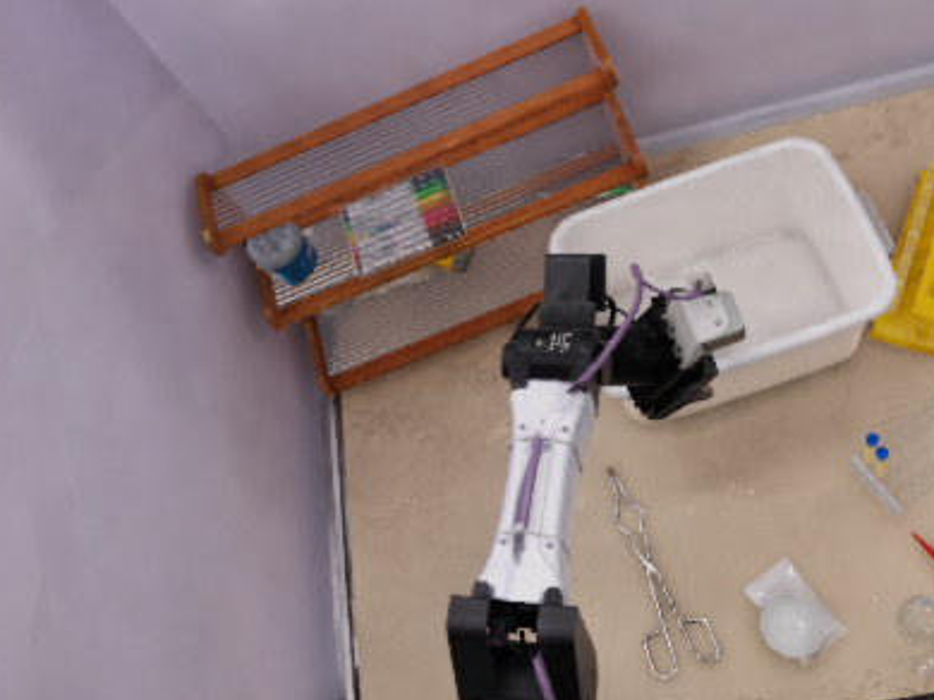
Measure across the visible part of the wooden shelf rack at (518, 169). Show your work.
Physical span ≈ 49.7 cm
Edges: (259, 289), (629, 128)
Span in the image = √((629 − 259)² + (289 − 128)²) = 404 px
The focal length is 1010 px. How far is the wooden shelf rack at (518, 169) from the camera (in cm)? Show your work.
Distance = focal length × physical span ÷ span in the image = 1010 × 49.7 ÷ 404 = 124.2 cm
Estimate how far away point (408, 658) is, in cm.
114.9
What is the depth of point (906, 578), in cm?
106.4
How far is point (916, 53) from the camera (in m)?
1.32
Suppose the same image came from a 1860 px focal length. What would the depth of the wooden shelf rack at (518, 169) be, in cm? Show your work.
Distance = focal length × physical span ÷ span in the image = 1860 × 49.7 ÷ 404 = 228.8 cm
